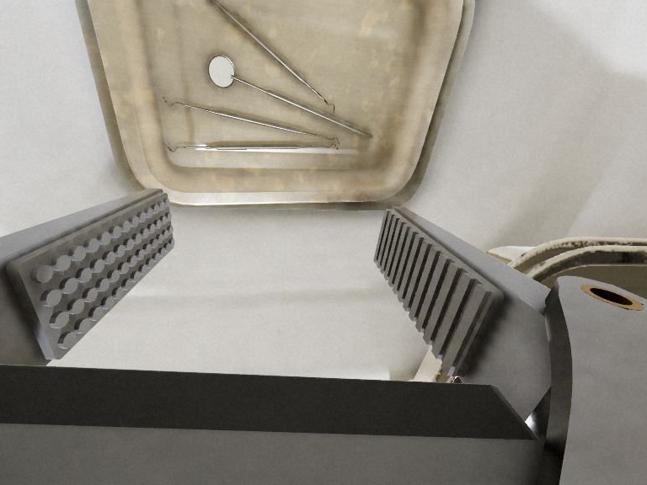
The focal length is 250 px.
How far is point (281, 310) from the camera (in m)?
0.23
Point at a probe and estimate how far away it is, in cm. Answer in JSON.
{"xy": [265, 146], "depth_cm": 22.1}
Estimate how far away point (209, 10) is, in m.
0.17
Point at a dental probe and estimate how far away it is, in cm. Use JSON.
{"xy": [280, 60], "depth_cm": 19.2}
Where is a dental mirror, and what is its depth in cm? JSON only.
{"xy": [224, 70], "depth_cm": 18.7}
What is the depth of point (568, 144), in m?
0.20
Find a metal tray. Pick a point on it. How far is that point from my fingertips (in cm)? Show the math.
Where the fingertips would meet: at (278, 218), depth ≈ 10.5 cm
Metal tray: at (382, 87), depth ≈ 22.7 cm
Ahead = object depth - fingertip depth = 22.7 - 10.5 = 12.2 cm
Right of the fingertips ≈ 8.6 cm
Down from the fingertips ≈ -13.1 cm
Total distance = √(ahead² + right² + down²) = √(12.2² + 8.6² + (-13.1)²) = 19.9 cm
